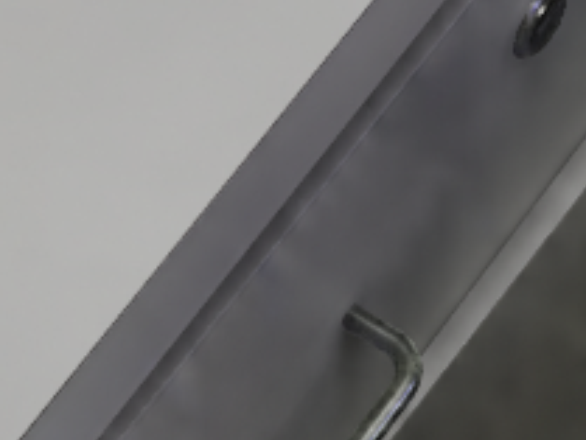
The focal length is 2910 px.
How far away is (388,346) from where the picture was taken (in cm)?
80.7

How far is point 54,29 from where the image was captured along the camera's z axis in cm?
71.4

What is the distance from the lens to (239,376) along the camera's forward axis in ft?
2.50

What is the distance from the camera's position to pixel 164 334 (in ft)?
2.31

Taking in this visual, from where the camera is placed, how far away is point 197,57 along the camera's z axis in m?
0.71

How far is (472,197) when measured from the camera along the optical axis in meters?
0.86

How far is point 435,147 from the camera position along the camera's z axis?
806 millimetres

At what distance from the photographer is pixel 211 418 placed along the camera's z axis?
0.76 m

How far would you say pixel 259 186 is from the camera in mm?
708

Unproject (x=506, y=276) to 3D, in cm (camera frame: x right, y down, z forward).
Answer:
(6.7, 1.8, 91.1)

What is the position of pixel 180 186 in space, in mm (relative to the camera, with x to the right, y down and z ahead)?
(-27, -8, 689)

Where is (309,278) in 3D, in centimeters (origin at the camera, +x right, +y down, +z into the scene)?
(0.4, 1.6, 77.0)
